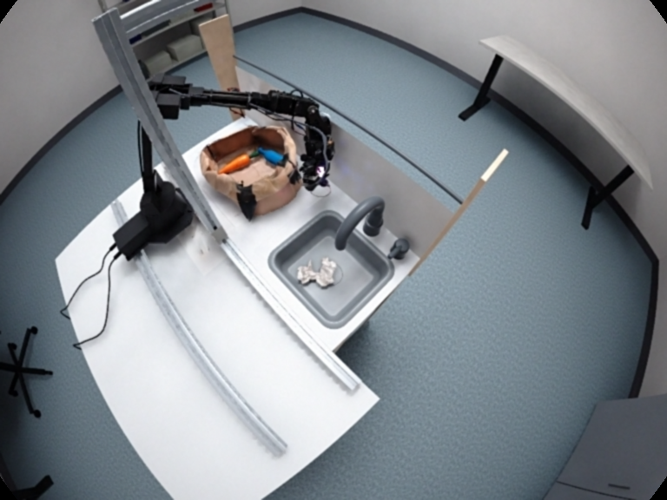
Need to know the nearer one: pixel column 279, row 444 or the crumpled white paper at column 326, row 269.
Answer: pixel column 279, row 444
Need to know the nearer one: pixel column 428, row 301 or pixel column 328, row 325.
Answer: pixel column 328, row 325
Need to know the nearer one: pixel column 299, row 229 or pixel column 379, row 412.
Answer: pixel column 299, row 229
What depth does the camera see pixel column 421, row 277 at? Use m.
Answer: 1.406
